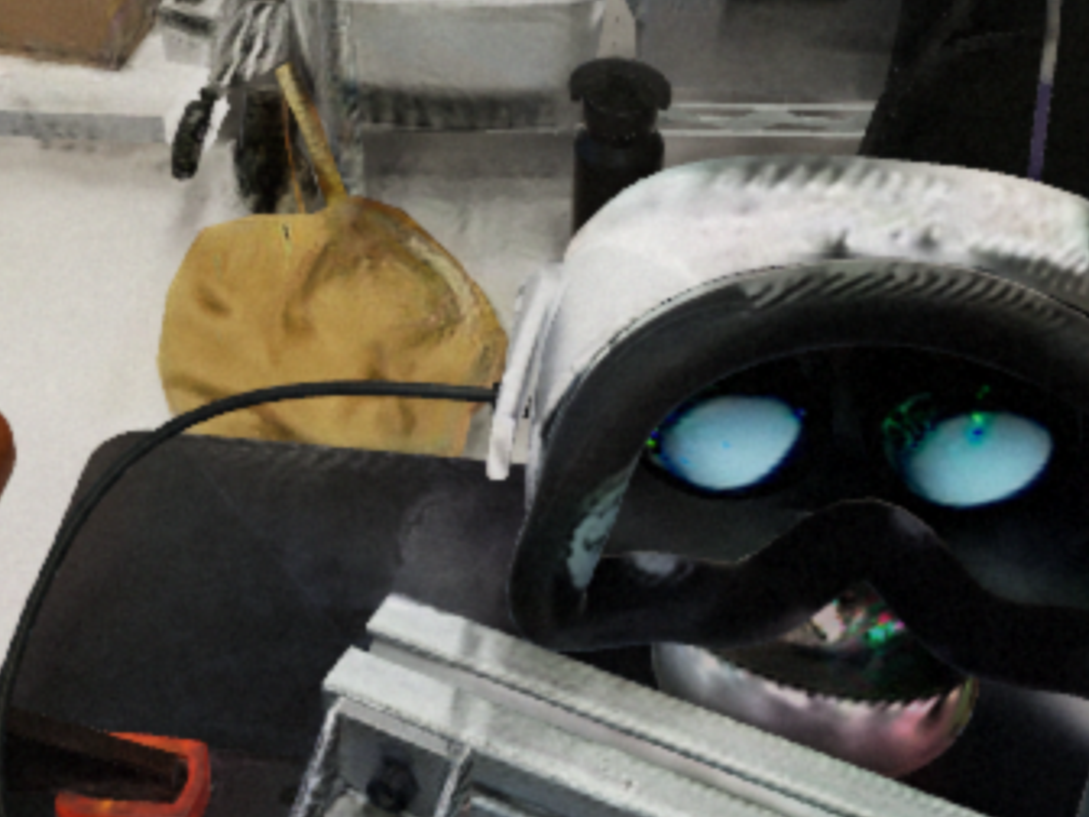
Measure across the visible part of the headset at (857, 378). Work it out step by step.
Real span ≈ 12.0 cm
Edge pixels: (834, 599), (881, 159)
Apparent span = √((881 - 834)² + (599 - 159)²) = 443 px
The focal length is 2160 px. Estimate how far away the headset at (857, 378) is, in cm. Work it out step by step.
Depth = focal length × real span / apparent span = 2160 × 12.0 / 443 = 58.5 cm
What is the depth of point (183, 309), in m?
1.84
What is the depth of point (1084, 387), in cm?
53.6
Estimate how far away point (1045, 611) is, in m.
0.56
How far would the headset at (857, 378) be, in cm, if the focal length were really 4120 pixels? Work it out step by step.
Depth = focal length × real span / apparent span = 4120 × 12.0 / 443 = 111.6 cm
